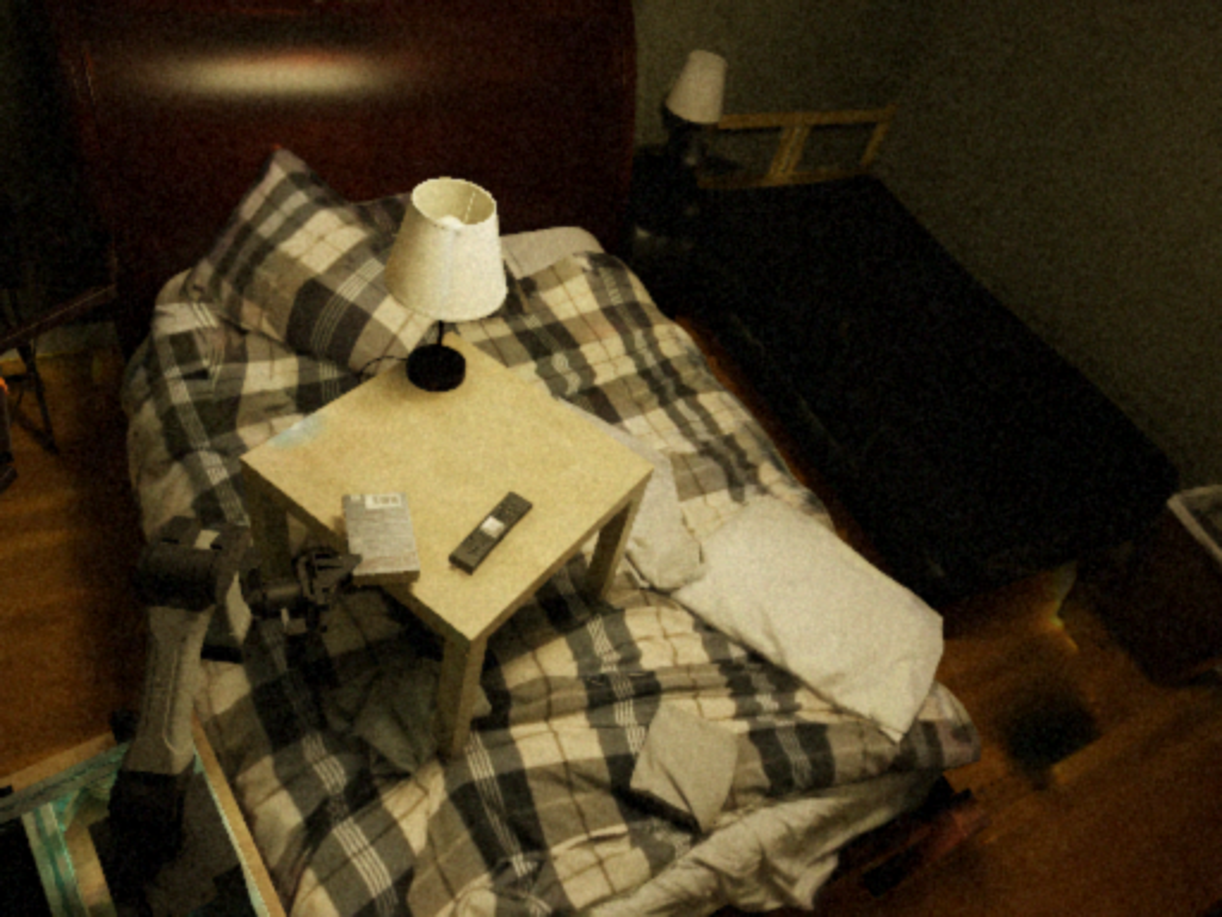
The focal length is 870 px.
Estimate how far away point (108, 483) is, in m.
2.69
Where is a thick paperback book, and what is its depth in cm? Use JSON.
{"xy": [380, 528], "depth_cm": 144.7}
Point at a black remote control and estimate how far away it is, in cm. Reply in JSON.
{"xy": [480, 536], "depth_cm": 150.8}
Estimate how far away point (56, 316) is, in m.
1.27
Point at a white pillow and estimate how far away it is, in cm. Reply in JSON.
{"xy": [865, 643], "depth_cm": 197.0}
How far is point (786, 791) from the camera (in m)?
1.76
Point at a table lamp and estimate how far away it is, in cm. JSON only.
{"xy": [421, 271], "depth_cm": 151.2}
